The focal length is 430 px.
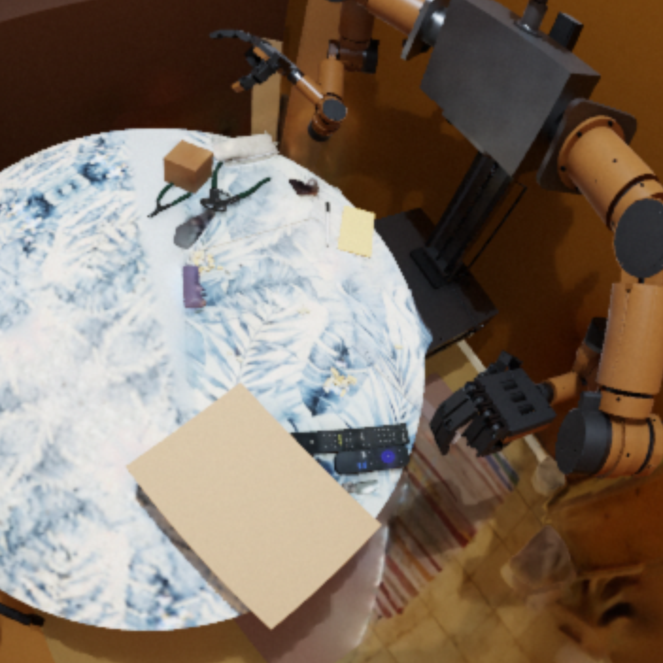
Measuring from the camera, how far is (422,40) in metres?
0.90

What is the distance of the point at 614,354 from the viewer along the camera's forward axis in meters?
0.54

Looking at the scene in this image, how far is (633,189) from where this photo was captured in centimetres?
57.3

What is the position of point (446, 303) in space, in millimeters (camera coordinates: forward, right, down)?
(1491, 405, -88)

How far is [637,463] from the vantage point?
52.3 cm

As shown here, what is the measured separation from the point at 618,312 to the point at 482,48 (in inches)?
23.46

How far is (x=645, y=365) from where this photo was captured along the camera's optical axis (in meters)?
0.50

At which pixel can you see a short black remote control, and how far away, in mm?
[393,458], 764 mm

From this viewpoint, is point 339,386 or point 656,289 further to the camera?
point 339,386

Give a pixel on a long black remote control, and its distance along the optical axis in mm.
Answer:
(314,444), 746 mm

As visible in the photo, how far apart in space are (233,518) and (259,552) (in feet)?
0.20

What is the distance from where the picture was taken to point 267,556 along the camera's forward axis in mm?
543

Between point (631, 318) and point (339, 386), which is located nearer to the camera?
point (631, 318)

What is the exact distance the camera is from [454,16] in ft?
2.45

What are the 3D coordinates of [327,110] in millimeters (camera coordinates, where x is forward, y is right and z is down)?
(1084, 5, -602)

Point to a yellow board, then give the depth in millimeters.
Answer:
[354,220], 1039 millimeters

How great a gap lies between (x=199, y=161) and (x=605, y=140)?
866mm

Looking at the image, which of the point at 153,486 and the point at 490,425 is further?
the point at 490,425

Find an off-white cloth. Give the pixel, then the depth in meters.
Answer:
(259, 152), 1.049 meters

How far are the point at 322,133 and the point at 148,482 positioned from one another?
103.5 centimetres

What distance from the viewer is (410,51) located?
0.89 metres
